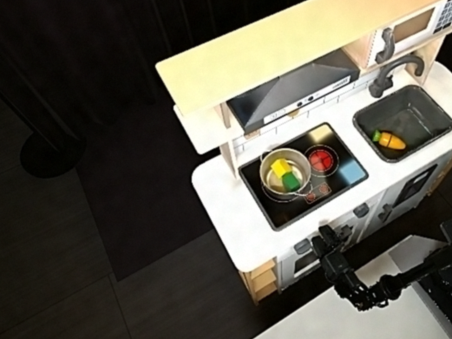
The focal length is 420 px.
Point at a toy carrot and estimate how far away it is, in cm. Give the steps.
Position in the image: (396, 144)
Edge pixels: (373, 135), (405, 146)
Apparent span = sqrt((405 - 373)^2 + (146 - 135)^2) = 34 px
Actual span: about 9.3 cm
Depth = focal length * actual span / apparent span = 420 * 9.3 / 34 = 114.9 cm
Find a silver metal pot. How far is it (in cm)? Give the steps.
Position in the image: (271, 187)
Edge pixels: (284, 148), (287, 199)
Apparent span = sqrt((287 - 284)^2 + (199 - 148)^2) = 51 px
Actual span: about 12.5 cm
Depth = focal length * actual span / apparent span = 420 * 12.5 / 51 = 102.9 cm
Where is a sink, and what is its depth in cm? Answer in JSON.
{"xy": [411, 112], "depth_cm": 122.6}
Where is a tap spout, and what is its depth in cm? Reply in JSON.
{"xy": [382, 78], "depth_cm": 111.6}
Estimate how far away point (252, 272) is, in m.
1.104
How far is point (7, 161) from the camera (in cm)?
169.3
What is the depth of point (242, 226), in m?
0.979
